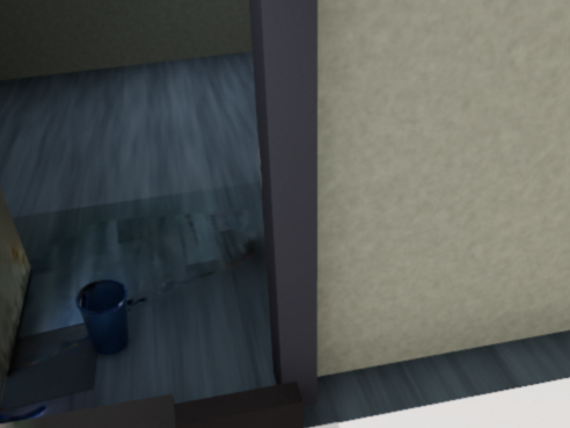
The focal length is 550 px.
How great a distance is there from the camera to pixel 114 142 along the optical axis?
3062 mm

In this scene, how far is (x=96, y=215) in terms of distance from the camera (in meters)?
2.453

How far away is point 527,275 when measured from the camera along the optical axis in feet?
5.326

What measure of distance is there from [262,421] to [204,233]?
101.1 centimetres

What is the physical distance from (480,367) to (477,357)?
0.119 feet

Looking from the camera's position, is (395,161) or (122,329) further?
(122,329)

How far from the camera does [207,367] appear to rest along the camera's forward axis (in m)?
1.715

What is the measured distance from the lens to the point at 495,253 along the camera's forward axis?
5.072ft

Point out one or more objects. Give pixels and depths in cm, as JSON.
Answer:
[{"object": "blue waste bin", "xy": [102, 312], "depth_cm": 163.4}]

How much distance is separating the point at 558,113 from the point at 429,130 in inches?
12.62

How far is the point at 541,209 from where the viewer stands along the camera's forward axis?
1.492m

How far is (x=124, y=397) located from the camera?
1626mm

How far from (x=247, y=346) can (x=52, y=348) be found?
644 millimetres

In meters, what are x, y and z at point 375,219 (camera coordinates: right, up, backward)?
(0.225, -0.015, -1.392)

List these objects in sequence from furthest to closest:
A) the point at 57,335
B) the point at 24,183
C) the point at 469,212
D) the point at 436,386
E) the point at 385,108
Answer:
the point at 24,183
the point at 57,335
the point at 436,386
the point at 469,212
the point at 385,108

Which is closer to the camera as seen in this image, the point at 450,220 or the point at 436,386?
the point at 450,220

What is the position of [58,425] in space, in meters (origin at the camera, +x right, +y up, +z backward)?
(-0.582, -0.542, -1.389)

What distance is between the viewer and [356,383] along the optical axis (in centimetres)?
165.1
